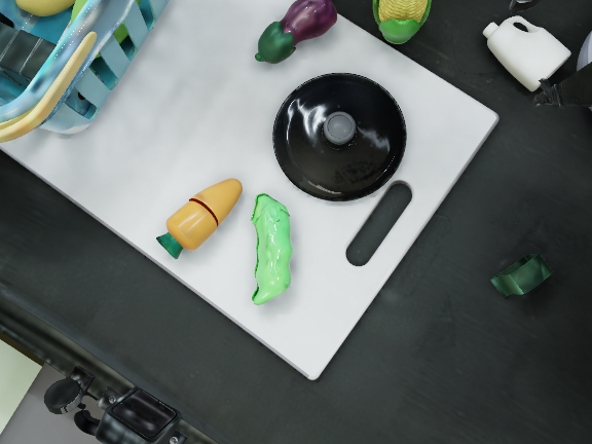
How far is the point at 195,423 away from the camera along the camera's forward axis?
0.429 meters

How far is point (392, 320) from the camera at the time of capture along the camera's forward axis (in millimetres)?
431

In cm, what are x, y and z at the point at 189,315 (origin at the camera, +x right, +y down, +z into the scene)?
(-9.1, 8.0, 44.4)

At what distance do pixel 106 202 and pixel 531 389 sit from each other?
394mm

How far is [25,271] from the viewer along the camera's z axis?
0.461 m

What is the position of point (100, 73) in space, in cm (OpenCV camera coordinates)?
(-17.9, -13.6, 47.4)

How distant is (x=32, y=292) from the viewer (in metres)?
0.458

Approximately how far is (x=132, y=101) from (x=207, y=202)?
0.133 meters

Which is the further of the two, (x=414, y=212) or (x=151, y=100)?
(x=151, y=100)

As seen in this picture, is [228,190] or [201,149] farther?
[201,149]

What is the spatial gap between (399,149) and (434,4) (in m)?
0.147

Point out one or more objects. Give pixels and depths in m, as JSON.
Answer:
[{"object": "purple eggplant", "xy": [292, 26], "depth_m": 0.440}, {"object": "orange carrot", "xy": [183, 223], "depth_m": 0.412}, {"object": "small white toy jug", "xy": [529, 66], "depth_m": 0.428}, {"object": "black round disc", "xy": [360, 126], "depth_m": 0.440}, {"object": "green pea pod", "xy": [271, 274], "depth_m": 0.403}]

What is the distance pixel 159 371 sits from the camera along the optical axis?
43.9 cm

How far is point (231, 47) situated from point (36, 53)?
0.165m

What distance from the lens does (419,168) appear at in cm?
44.3

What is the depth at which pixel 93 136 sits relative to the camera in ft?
1.537

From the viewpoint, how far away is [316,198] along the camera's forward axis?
0.445 meters
